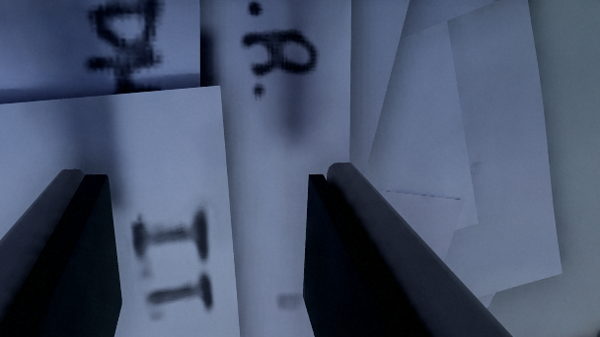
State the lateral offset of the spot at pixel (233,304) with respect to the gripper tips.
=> Right by 0.4cm
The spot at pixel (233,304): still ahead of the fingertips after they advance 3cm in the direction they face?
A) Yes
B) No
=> B
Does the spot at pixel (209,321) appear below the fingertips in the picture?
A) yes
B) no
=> A
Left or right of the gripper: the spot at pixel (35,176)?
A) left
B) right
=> A
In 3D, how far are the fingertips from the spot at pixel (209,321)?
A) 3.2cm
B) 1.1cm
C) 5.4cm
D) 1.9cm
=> A
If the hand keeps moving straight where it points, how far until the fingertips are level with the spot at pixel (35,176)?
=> 1.6cm
